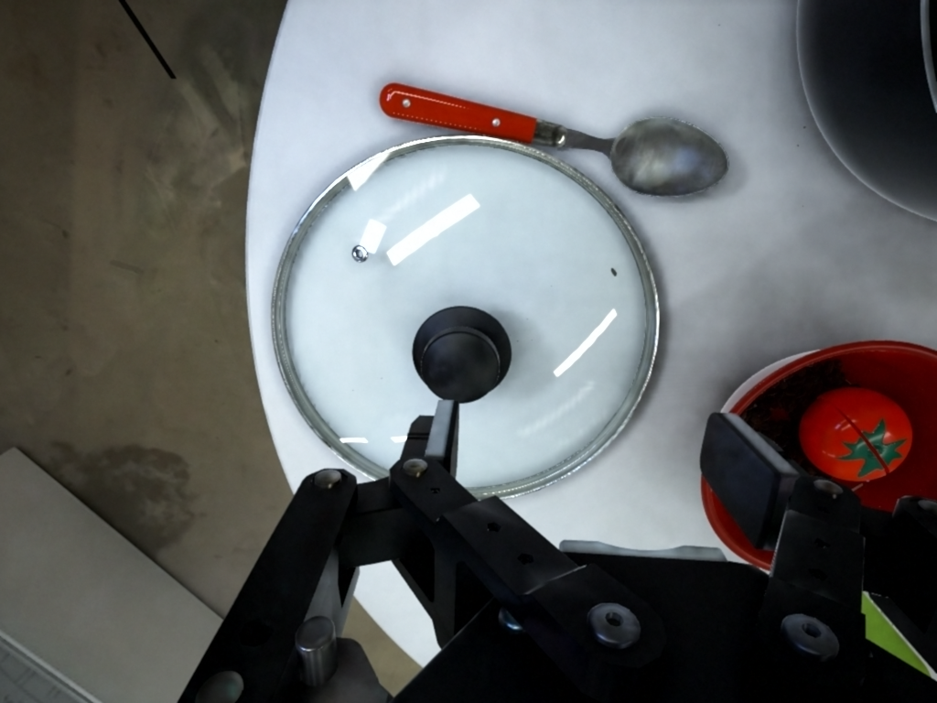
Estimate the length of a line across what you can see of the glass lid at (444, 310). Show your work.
True span: about 24.3 cm
Edge pixels: (275, 278), (656, 351)
Span in pixels = sqrt((656 - 275)^2 + (351 - 278)^2) = 388 px
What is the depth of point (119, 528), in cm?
133.9
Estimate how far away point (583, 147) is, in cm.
29.4
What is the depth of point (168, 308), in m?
1.118
